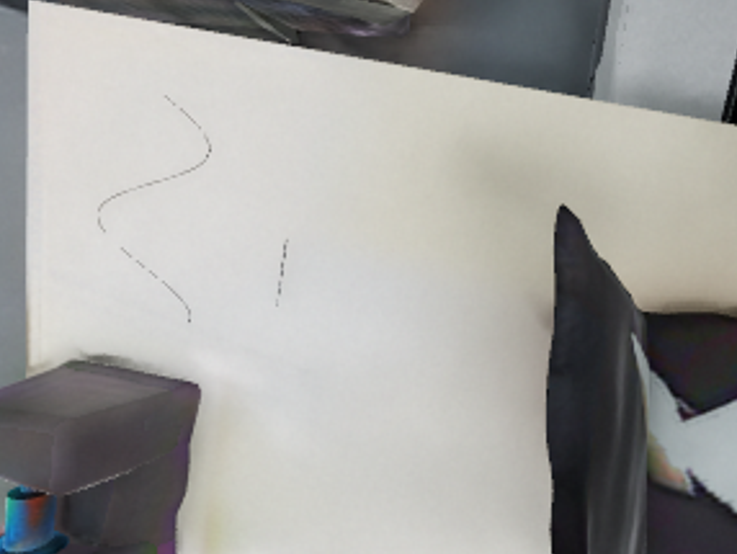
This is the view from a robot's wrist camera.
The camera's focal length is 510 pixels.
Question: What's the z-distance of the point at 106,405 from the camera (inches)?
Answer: The camera is 12.4 in from the point at 106,405.

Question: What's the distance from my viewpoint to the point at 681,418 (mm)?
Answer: Close to 229 mm.

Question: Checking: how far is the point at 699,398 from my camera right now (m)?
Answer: 0.226 m or so.

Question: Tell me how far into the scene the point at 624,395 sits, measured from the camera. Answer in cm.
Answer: Looks like 19.0 cm.

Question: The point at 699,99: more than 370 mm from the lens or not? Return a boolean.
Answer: true

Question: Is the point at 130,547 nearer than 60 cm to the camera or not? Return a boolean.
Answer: true

